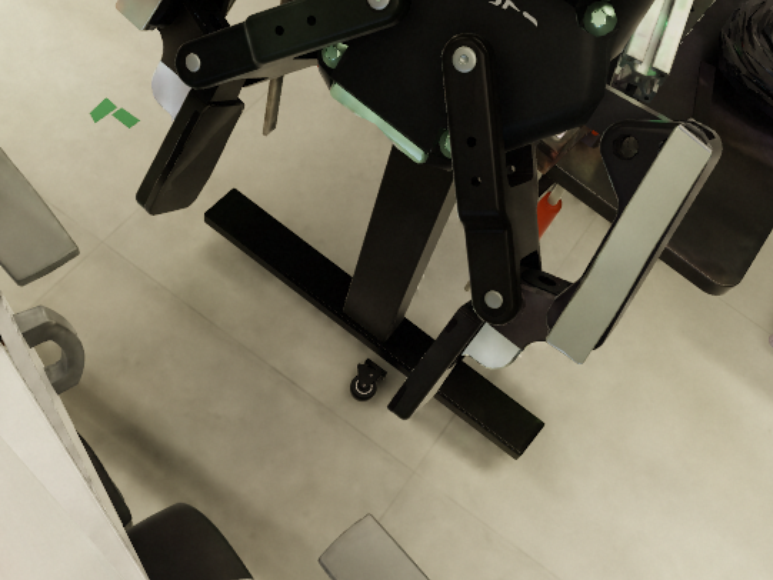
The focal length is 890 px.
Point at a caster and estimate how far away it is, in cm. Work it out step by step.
Pixel: (365, 387)
Edges: (354, 399), (375, 363)
Apparent size = √((375 − 354)² + (399 − 363)²) = 42 px
Physical size ≈ 6.6 cm
Depth = focal length × physical size / apparent size = 890 × 6.6 / 42 = 139.9 cm
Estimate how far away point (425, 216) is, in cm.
102.8
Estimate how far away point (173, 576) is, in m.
0.78
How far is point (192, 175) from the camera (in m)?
0.25
